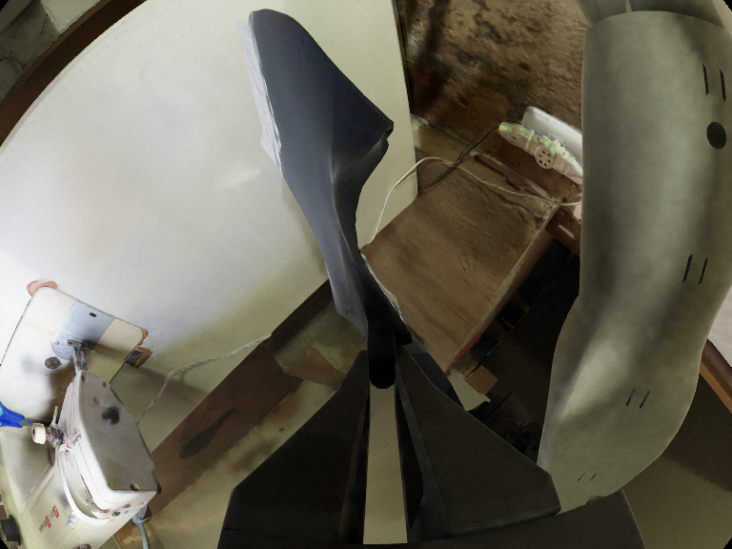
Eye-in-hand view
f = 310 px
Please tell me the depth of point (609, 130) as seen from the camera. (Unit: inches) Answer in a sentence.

The depth of point (609, 130) is 3.7in.

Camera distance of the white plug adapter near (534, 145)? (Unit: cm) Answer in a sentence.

The white plug adapter near (534, 145) is at a depth of 35.9cm.

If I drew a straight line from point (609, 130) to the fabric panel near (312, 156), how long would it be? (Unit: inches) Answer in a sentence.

The vector from point (609, 130) to the fabric panel near (312, 156) has a length of 4.9in.

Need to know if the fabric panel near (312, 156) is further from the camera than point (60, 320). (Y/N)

N

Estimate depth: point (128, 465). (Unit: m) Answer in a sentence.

In this image, the depth of point (128, 465) is roughly 0.195m.

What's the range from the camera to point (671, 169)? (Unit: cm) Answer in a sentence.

Point (671, 169) lies at roughly 7.1cm from the camera.

